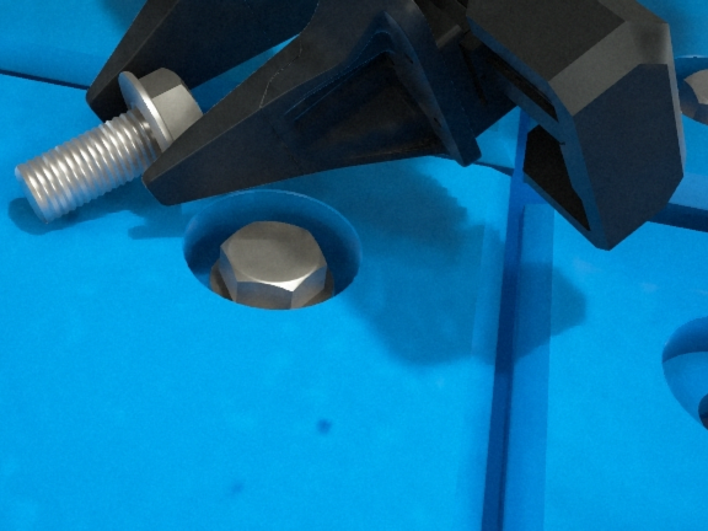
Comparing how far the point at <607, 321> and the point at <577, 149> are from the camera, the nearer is the point at <577, 149>.
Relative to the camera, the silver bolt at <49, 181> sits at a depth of 26 cm.
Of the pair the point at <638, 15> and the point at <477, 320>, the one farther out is the point at <477, 320>.
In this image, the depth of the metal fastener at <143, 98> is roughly 26 cm.
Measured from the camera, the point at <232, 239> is 27 cm away.
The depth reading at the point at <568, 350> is 26 cm.
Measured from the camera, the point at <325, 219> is 29 cm away.
